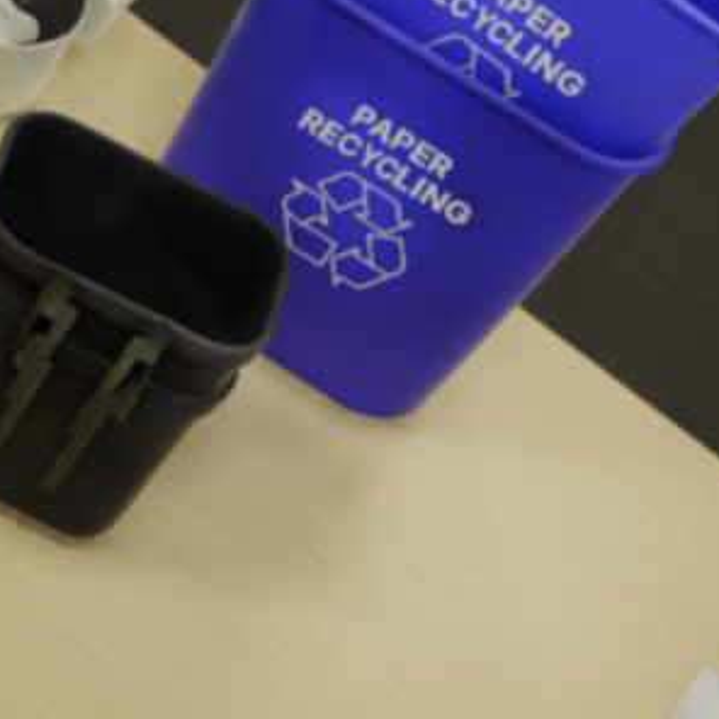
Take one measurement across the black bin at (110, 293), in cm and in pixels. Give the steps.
True size ≈ 18.7 cm
Edge pixels: (38, 448), (169, 167)
Size in pixels = √((169 - 38)² + (448 - 167)²) = 310 px
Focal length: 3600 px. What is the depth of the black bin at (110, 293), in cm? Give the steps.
Distance = focal length × true size / size in pixels = 3600 × 18.7 / 310 = 217.2 cm
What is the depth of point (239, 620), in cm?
224.9
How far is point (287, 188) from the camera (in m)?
2.330
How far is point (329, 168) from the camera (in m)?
2.310
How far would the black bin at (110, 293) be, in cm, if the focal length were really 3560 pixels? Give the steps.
Distance = focal length × true size / size in pixels = 3560 × 18.7 / 310 = 214.7 cm
